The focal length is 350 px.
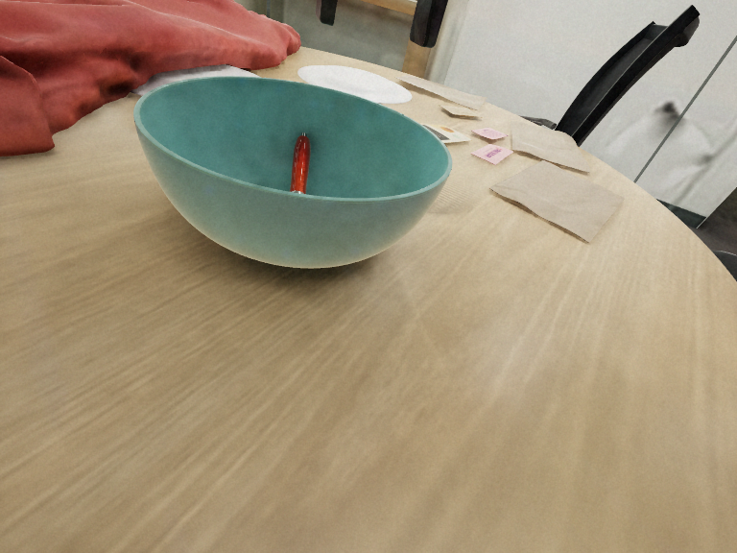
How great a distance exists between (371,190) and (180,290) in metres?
0.155

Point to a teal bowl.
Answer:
[245,129]

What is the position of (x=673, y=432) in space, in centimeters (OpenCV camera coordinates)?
(15.3, 7.8, 17.6)

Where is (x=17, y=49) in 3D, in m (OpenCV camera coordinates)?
(-0.250, -0.162, 0.249)

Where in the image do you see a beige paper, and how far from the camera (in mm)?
[557, 197], 376 mm

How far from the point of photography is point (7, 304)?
15.6cm

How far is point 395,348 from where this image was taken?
7.12 inches

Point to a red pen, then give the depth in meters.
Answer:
[301, 156], 0.249 meters

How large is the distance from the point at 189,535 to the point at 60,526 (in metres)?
0.037

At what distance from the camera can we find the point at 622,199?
16.16 inches

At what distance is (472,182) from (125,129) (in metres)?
0.326

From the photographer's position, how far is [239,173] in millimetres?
260

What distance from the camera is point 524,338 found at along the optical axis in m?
0.205

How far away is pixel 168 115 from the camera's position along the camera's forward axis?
208mm

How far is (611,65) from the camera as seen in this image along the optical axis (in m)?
0.958

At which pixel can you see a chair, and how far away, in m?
(630,55), 0.914 m

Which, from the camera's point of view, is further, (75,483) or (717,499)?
(717,499)

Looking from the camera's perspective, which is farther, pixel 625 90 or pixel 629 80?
pixel 625 90

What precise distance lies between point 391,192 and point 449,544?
21.1 cm

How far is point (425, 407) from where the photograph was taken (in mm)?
159

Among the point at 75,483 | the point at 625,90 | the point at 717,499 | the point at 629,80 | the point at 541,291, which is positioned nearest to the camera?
the point at 75,483
